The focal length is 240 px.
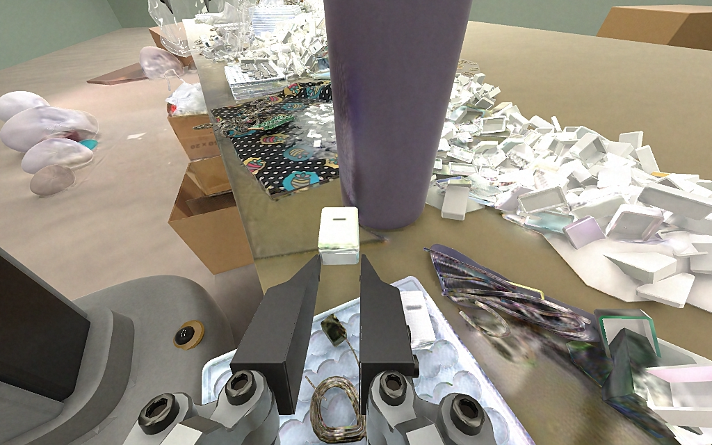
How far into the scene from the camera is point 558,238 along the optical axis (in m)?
0.177

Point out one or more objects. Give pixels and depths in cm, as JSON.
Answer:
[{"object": "white case", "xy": [344, 232], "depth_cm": 10.9}, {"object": "loose wire coil", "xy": [347, 385], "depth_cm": 10.9}]

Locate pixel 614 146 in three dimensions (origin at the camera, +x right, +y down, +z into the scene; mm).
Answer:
(264, -78, 244)

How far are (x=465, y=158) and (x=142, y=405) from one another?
0.727 metres

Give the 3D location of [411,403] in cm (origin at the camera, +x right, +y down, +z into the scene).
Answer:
(1.0, 3.4, 4.5)

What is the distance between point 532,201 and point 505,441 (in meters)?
0.156

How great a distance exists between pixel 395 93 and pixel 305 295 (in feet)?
0.337

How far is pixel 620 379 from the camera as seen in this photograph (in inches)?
4.27

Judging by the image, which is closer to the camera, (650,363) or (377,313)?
(377,313)

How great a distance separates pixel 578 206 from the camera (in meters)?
0.168

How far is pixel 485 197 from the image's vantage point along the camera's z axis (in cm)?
21.1

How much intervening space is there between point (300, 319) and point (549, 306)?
5.81 inches

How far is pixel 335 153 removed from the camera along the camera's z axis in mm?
276

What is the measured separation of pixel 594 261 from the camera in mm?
157

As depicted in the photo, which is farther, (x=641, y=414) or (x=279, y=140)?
(x=279, y=140)

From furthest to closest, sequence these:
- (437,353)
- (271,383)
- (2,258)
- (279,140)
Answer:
(2,258), (279,140), (437,353), (271,383)

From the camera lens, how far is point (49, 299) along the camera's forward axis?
1.424 ft

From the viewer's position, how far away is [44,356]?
1.294 ft
